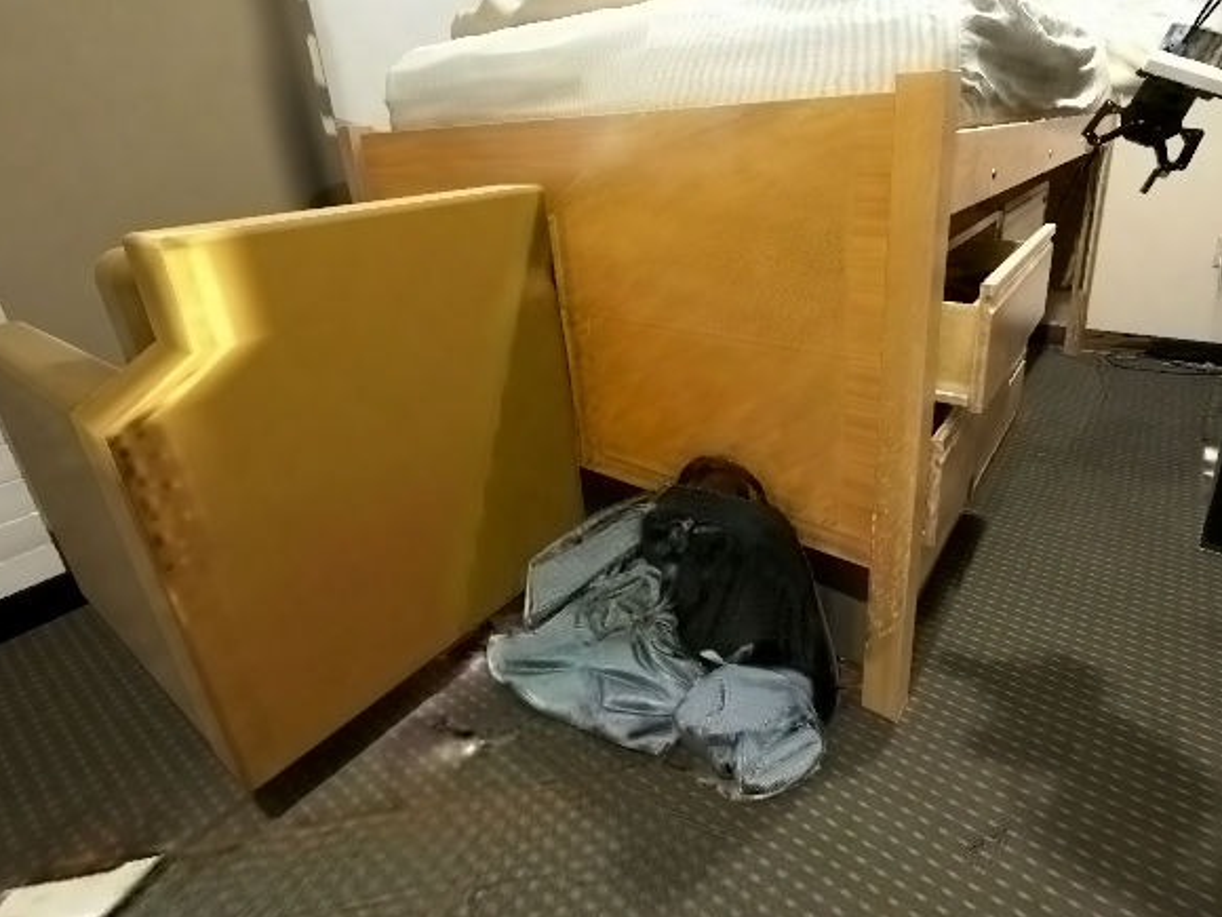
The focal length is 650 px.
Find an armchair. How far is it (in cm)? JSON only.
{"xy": [414, 410], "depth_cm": 103.9}
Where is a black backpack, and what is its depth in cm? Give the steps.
Position in the image: (763, 595)
Edges: (680, 628), (811, 570)
Span in pixels = sqrt((811 - 680)^2 + (628 - 570)^2) = 143 px
Actual span: about 26.6 cm
Distance = focal length * actual span / span in pixels = 650 * 26.6 / 143 = 120.9 cm
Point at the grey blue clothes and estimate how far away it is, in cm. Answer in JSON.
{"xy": [645, 681], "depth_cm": 112.6}
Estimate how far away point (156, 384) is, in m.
0.762
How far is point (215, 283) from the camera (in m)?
0.789
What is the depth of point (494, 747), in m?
1.100
